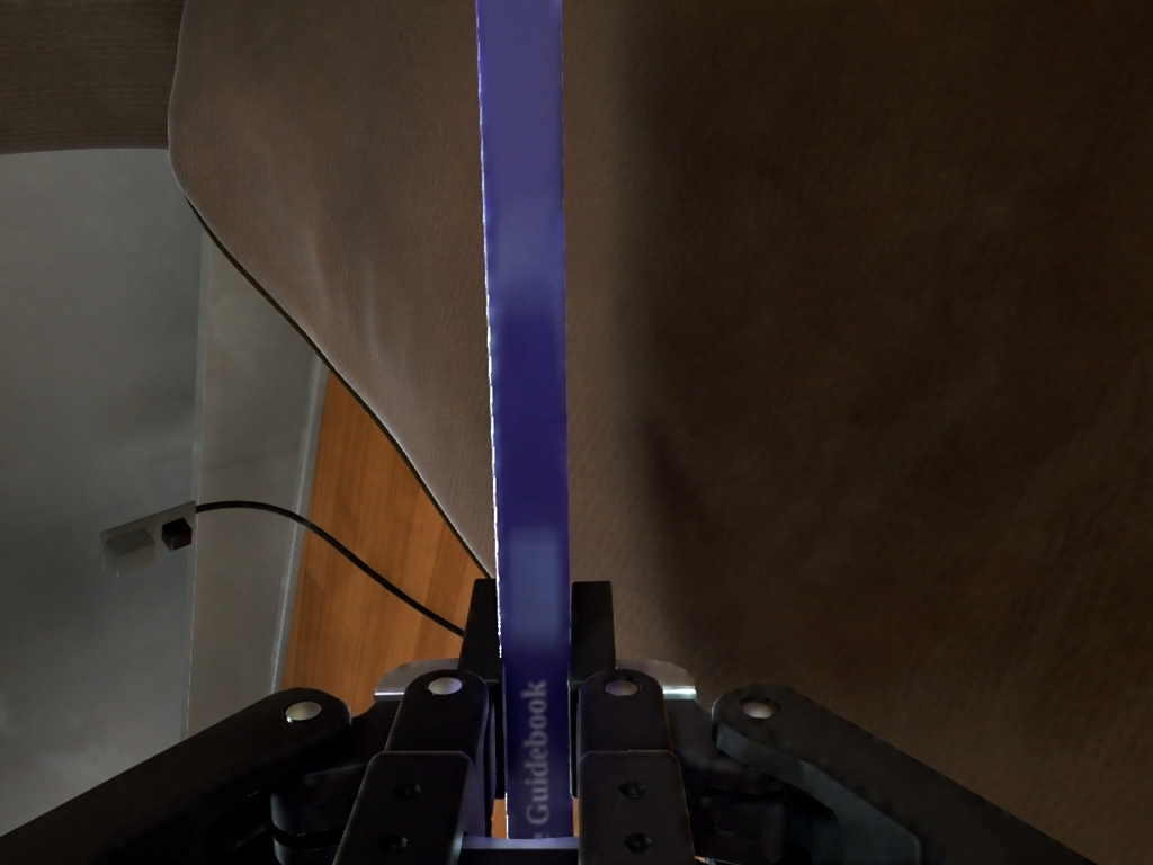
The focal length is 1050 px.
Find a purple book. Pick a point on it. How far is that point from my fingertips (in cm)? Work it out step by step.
Where the fingertips would meet: at (543, 629), depth ≈ 19.1 cm
Purple book: at (541, 752), depth ≈ 16.3 cm
Forward = object depth - fingertip depth = 16.3 - 19.1 = -2.8 cm
Right of the fingertips ≈ 0.0 cm
Down from the fingertips ≈ 1.4 cm
Total distance = √(forward² + right² + down²) = √((-2.8)² + 0.0² + 1.4²) = 3.1 cm
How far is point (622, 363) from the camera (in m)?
0.306
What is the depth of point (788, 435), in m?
0.271
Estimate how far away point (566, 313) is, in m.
0.317
